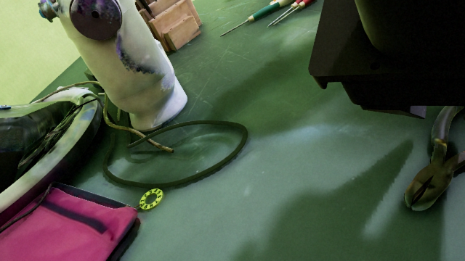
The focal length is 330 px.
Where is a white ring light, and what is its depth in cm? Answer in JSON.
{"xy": [88, 116], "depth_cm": 39.5}
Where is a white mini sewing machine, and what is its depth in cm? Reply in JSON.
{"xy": [147, 82], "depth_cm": 34.2}
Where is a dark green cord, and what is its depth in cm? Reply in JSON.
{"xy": [192, 177], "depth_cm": 28.2}
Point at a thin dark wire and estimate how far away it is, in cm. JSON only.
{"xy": [2, 228], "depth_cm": 29.4}
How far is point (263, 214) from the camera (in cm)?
23.0
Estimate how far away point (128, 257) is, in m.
0.247
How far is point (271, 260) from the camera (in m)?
0.202
